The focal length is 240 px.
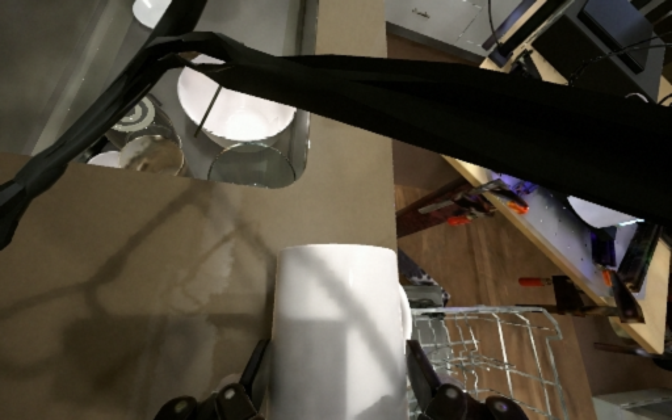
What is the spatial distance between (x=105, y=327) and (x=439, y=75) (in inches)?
8.84

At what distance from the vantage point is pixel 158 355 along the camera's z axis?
0.513ft

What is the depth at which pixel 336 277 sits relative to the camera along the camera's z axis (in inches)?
4.89

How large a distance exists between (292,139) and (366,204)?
11.27 inches

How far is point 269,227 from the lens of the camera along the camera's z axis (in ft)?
0.662

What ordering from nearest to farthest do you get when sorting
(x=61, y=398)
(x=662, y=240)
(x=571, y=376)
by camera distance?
(x=61, y=398) → (x=662, y=240) → (x=571, y=376)

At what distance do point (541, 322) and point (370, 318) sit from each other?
1.849 m

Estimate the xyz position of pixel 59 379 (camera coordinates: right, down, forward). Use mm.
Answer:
(-164, 101, 140)

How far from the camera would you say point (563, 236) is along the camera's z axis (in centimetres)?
49.7

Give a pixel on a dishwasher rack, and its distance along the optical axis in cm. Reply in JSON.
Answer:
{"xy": [421, 305], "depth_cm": 41.9}

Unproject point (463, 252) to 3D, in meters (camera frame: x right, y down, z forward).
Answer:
(0.750, 0.250, 1.382)

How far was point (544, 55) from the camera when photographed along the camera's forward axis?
71.5 centimetres

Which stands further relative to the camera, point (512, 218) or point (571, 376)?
point (571, 376)

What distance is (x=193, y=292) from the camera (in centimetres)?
17.2

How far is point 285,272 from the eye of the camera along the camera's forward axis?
13.8 cm

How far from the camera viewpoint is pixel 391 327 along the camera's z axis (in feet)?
0.421

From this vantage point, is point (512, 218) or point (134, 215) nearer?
point (134, 215)

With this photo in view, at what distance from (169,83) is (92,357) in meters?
0.474
